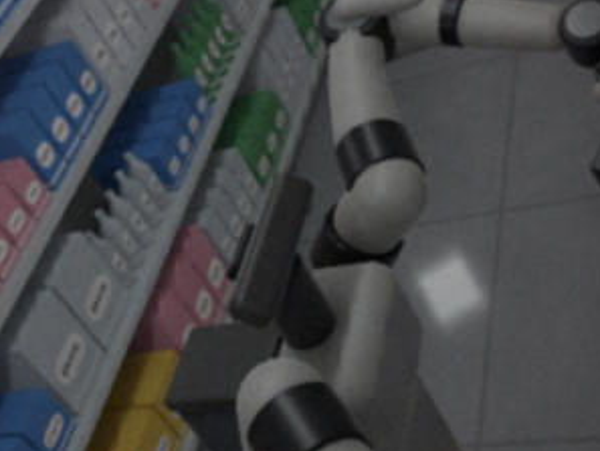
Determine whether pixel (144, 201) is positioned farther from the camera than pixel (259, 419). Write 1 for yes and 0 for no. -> 1
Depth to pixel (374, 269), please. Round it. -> Approximately 102 cm.
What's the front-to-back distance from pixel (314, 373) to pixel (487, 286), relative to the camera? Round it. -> Approximately 185 cm.
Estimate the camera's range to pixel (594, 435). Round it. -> Approximately 223 cm.
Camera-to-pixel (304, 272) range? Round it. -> Approximately 94 cm.
